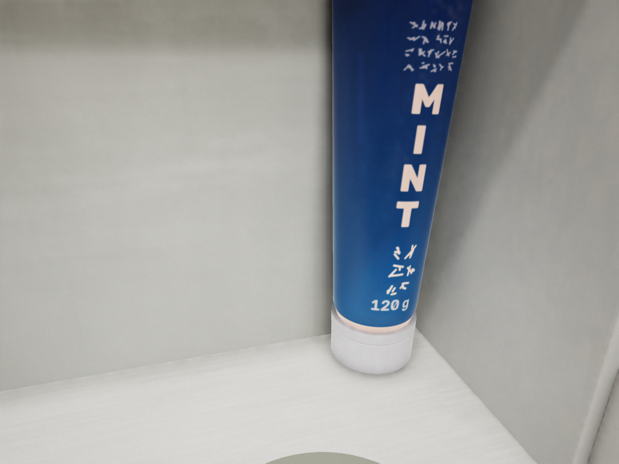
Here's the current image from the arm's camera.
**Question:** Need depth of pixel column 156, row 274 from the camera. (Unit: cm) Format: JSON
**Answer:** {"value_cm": 18.2}

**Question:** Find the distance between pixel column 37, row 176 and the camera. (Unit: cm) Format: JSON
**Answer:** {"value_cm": 15.6}

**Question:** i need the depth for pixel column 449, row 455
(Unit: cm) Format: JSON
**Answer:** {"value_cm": 15.6}

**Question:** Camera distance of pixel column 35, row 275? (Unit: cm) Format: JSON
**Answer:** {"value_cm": 16.8}

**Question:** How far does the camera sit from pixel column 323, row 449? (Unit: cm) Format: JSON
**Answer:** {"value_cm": 15.7}

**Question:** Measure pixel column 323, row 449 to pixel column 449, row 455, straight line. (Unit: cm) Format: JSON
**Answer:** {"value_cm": 4.0}

